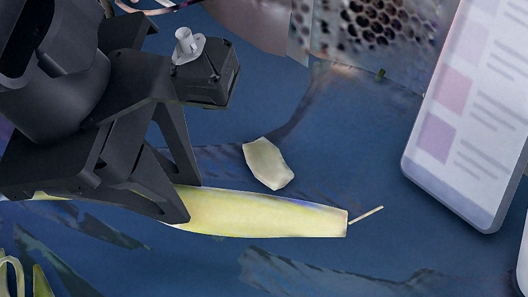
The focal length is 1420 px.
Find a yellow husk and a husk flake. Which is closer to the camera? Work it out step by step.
Yellow husk: at (295, 218), depth ≈ 76.7 cm
Husk flake: at (266, 168), depth ≈ 87.5 cm
Depths: 76.7 < 87.5
Closer: yellow husk
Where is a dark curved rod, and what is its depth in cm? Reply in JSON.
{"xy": [109, 9], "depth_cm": 99.9}
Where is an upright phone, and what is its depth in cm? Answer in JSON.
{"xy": [517, 44], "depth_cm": 80.4}
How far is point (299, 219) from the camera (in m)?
0.77
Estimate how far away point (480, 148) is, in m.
0.83
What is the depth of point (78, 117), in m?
0.69
